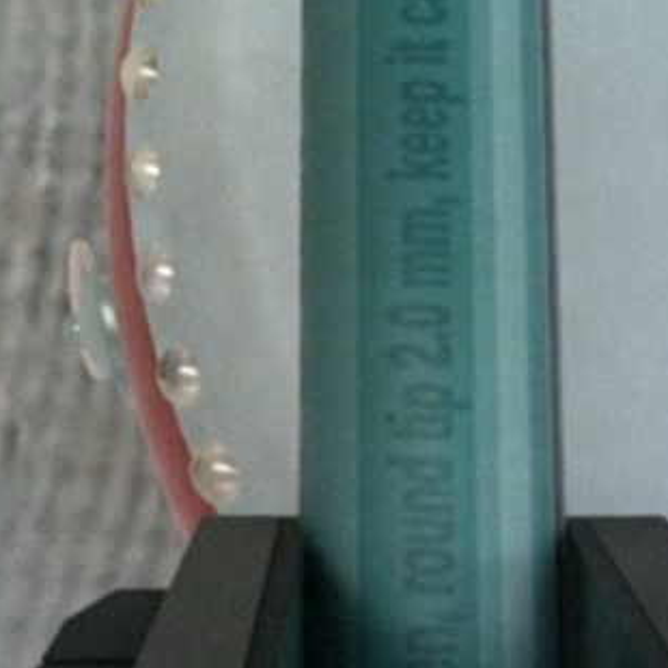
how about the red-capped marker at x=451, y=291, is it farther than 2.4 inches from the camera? Yes
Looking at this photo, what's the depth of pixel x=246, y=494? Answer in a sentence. Its depth is about 6.3 inches.
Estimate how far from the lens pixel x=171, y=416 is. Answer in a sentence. Its depth is about 6.7 inches.
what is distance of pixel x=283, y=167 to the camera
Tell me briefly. Roughly 6.0 inches.
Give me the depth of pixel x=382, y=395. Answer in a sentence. Pixel x=382, y=395 sits about 3.0 inches away.
